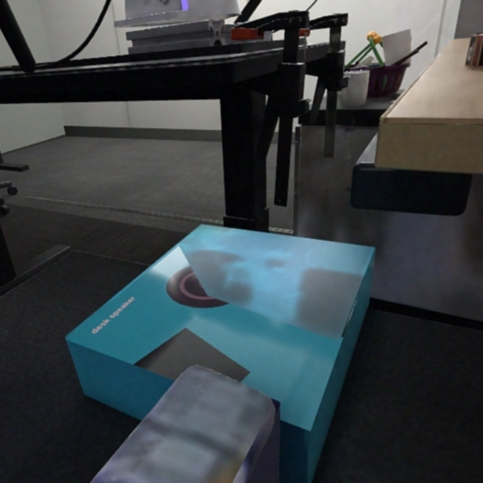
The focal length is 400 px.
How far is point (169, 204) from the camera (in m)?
2.15
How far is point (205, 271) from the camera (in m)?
0.26
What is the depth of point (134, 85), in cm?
47.2
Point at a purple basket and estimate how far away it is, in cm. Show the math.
Pixel: (392, 70)
Endpoints: (358, 53), (398, 89)
Size in pixels = √((398 - 358)² + (89 - 53)²) = 54 px
Real size ≈ 15.5 cm
Distance from the camera = focal length × real size / size in pixels = 400 × 15.5 / 54 = 114.8 cm
